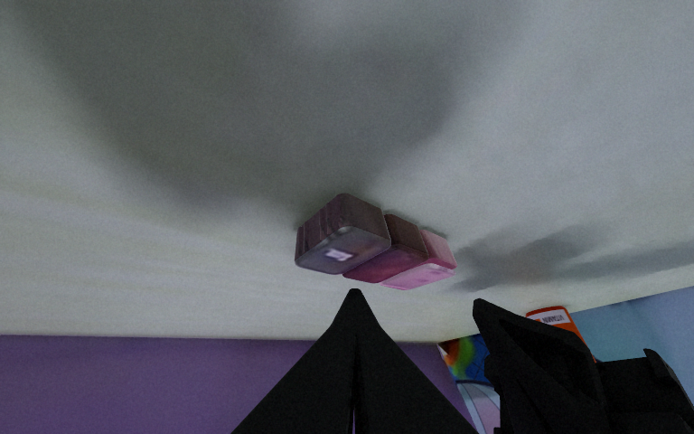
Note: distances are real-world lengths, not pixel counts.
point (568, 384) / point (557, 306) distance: 28cm.
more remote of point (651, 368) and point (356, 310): Point (651, 368).
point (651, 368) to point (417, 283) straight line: 15cm.
